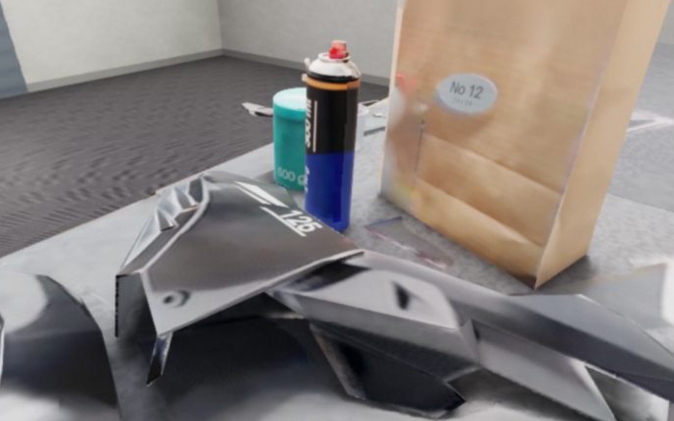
Relative to the camera, the motorcycle side cover near (51, 390) sits at a depth of 327 mm.
The spray can near (327, 122) lies at roughly 509 mm from the camera.
Pixel (433, 399) lies at roughly 363 mm from the camera.
